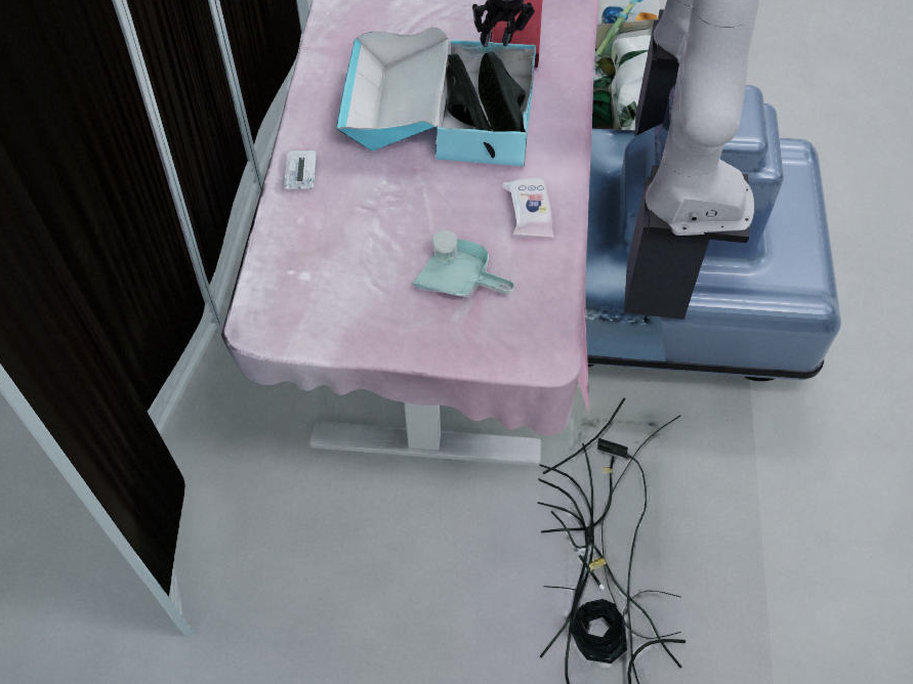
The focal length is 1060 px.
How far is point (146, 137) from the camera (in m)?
2.29
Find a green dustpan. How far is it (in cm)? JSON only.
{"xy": [469, 274], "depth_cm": 217.5}
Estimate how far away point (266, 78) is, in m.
3.19
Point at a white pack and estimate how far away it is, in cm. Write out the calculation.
Location: (527, 210)
Opposite edges: (522, 179), (534, 237)
Apparent span = √((534 - 522)² + (237 - 179)²) = 59 px
Actual span ≈ 13.2 cm
Depth = focal length · actual span / apparent span = 1060 · 13.2 / 59 = 237.2 cm
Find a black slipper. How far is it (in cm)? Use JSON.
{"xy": [496, 78], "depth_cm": 235.3}
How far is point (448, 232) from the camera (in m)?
2.17
